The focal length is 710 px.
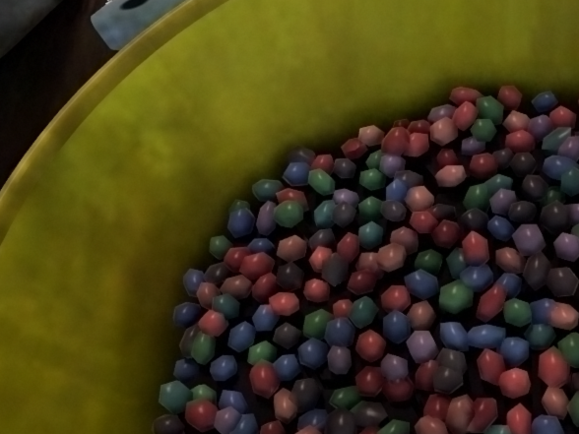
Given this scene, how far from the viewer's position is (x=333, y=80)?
0.536 ft

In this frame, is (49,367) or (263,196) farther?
(263,196)

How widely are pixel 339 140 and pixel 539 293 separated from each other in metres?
0.061

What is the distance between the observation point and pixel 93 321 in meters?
0.143

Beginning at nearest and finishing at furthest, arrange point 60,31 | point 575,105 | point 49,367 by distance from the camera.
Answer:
point 49,367, point 575,105, point 60,31

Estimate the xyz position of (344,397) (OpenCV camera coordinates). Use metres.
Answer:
(0.010, 0.033, 0.131)

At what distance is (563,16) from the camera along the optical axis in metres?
0.147

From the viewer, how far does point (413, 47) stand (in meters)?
0.160

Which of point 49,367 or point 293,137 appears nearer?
point 49,367

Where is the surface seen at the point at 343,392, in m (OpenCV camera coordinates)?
(0.010, 0.032, 0.131)

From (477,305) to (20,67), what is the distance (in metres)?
0.194

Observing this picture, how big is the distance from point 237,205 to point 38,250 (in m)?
0.043

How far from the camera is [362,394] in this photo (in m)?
0.131

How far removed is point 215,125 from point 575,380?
9.0cm

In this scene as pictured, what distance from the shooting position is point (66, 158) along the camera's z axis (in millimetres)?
142

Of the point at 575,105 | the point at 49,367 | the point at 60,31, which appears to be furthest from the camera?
the point at 60,31

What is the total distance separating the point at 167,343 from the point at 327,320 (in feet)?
0.121

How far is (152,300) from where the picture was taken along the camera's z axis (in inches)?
6.07

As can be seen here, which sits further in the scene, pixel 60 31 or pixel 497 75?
pixel 60 31

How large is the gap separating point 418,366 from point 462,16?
7.7 cm

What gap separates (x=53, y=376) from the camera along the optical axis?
134mm

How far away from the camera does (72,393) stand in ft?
0.445

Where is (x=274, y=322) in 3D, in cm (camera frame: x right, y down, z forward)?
(-0.3, 2.1, 14.4)
